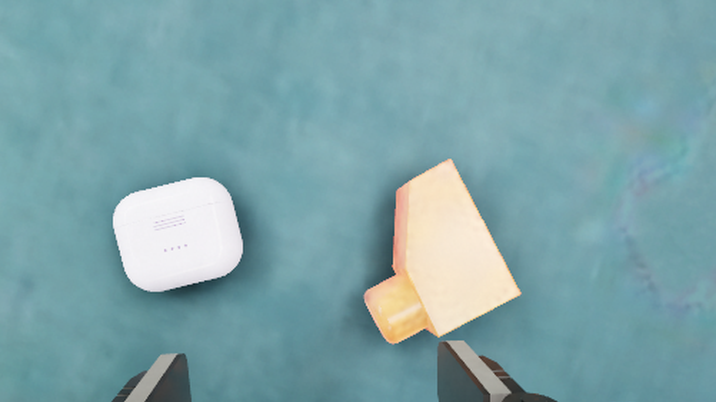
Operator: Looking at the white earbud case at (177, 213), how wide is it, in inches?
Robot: 2.0 inches
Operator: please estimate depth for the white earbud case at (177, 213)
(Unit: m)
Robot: 0.201 meters
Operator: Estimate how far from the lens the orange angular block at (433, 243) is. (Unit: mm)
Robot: 191 millimeters
